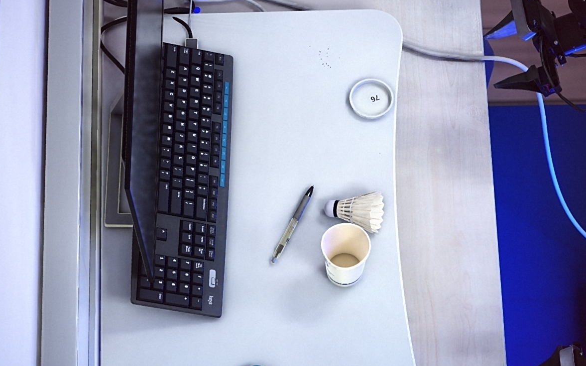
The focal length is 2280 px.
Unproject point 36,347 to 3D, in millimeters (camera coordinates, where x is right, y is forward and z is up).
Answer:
(-325, 2882, -209)

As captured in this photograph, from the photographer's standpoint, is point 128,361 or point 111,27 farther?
point 111,27

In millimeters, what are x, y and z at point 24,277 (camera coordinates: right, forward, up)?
(-325, 2759, -114)

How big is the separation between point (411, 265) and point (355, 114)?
0.247m

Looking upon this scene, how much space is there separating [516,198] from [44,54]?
4.666 feet

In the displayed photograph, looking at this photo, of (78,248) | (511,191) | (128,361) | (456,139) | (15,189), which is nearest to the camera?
(15,189)

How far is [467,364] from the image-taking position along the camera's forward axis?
3327 mm

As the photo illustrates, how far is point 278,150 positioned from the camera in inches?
134.51

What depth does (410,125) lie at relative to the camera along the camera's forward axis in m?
3.498

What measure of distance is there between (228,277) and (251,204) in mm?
124

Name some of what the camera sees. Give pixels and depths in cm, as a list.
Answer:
- white badminton shuttlecock (363,210): 331.7 cm
- black computer monitor (143,105): 312.4 cm
- white paper cup (347,241): 330.6 cm
- white round lid (361,98): 345.4 cm

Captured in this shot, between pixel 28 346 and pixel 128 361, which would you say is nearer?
pixel 28 346

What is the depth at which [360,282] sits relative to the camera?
3322 mm

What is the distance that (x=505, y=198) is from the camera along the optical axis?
4.273m

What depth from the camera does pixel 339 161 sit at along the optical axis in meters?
3.409

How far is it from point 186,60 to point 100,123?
0.528 feet

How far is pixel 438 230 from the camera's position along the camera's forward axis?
3.420m

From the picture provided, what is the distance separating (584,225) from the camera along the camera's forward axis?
4.250 meters
